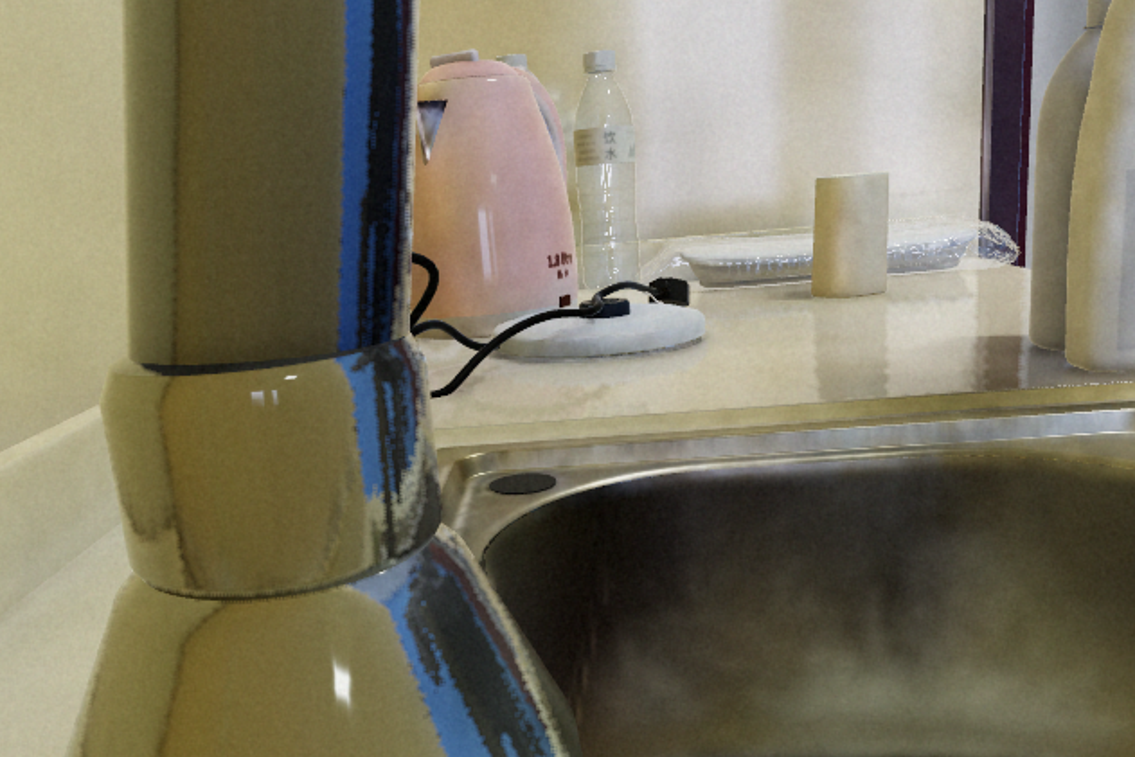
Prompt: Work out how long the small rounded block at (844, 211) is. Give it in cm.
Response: 10.2

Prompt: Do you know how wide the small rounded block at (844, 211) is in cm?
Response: 6.0

